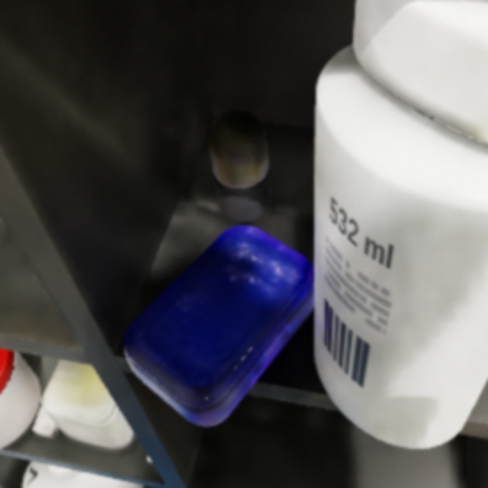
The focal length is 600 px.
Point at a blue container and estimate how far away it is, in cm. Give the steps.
Position in the image: (194, 352)
Endpoints: (157, 393), (284, 245)
Size in the image = √((284 − 157)² + (393 − 245)²) = 195 px
Actual size ≈ 10.2 cm
Depth = focal length × actual size ÷ size in the image = 600 × 10.2 ÷ 195 = 31.4 cm
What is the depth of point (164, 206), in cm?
37.3
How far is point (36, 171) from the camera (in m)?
0.23
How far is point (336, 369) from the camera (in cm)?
27.3
